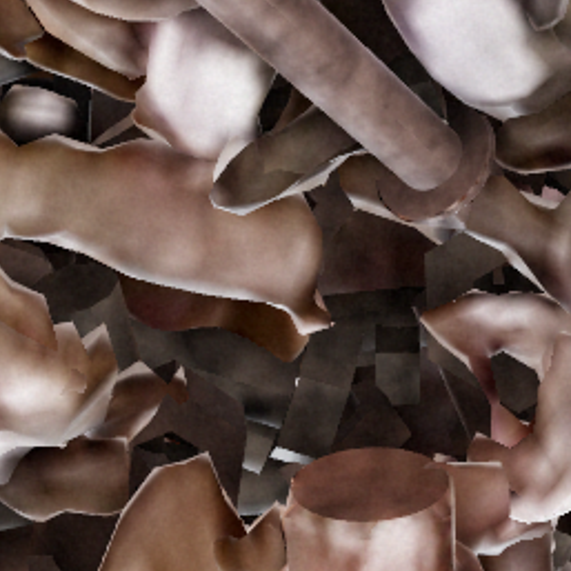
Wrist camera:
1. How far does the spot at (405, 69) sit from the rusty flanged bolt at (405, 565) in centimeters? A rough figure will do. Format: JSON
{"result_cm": 4}
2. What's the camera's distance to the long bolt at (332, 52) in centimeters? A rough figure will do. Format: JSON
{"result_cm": 13}
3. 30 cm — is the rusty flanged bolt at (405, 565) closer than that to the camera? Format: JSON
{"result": true}
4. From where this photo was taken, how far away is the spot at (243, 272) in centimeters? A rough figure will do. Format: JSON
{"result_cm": 14}
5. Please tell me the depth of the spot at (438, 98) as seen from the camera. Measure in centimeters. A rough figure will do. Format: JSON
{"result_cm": 14}
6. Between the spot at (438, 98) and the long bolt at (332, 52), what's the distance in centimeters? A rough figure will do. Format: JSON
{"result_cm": 2}
